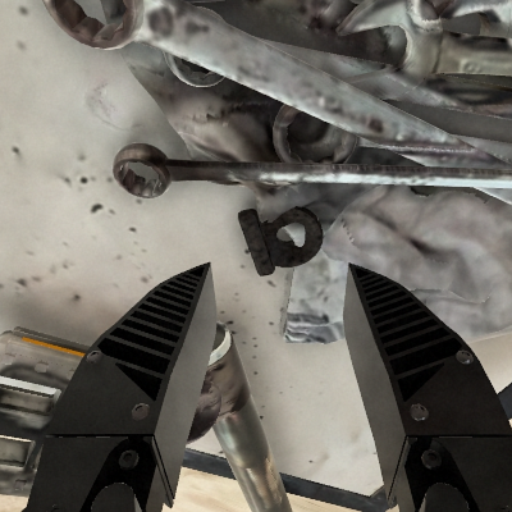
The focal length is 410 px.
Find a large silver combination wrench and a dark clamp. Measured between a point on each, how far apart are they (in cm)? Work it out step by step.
Large silver combination wrench: at (365, 119), depth: about 13.9 cm
Dark clamp: at (268, 255), depth: about 18.1 cm
Difference in the image plane: about 5.8 cm
Depth difference = 18.1 - 13.9 = 4.2 cm
Total distance = sqrt(difference in the image plane^2 + depth difference^2) = sqrt(5.8^2 + 4.2^2) = 7.2 cm
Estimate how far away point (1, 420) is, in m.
0.191
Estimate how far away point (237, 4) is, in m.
0.132
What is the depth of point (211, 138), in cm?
15.1
